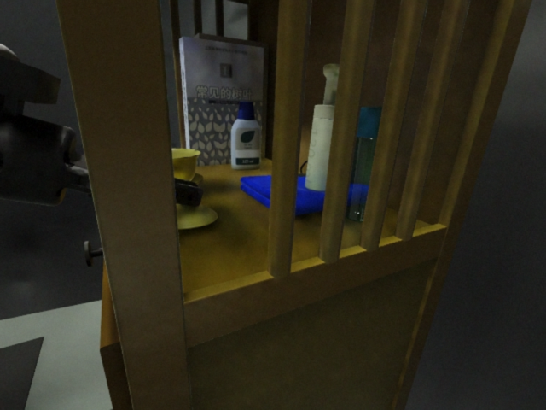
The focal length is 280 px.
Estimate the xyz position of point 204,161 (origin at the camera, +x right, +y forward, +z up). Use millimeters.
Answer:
(-151, 613, 97)

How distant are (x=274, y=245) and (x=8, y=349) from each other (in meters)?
1.258

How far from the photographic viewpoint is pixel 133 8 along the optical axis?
0.117m

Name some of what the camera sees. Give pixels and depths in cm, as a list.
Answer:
- small white bottle (251, 137): 56.9 cm

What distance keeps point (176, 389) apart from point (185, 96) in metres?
0.514

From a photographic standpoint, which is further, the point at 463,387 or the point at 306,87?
the point at 463,387

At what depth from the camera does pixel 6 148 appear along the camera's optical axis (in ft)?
0.700

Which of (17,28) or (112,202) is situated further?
(17,28)

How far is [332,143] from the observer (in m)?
0.203

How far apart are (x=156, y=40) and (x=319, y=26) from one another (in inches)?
17.82

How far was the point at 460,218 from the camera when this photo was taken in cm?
31.7

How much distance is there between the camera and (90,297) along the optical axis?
1.190 metres

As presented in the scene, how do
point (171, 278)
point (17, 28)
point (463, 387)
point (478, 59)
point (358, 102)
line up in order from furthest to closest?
1. point (17, 28)
2. point (463, 387)
3. point (478, 59)
4. point (358, 102)
5. point (171, 278)

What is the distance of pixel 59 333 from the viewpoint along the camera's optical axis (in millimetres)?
1025

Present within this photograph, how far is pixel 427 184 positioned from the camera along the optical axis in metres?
0.350

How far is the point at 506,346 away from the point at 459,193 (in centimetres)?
59.9

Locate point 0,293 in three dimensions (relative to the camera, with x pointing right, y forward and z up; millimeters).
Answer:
(-1046, 1067, -339)

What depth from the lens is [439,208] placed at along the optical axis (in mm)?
341
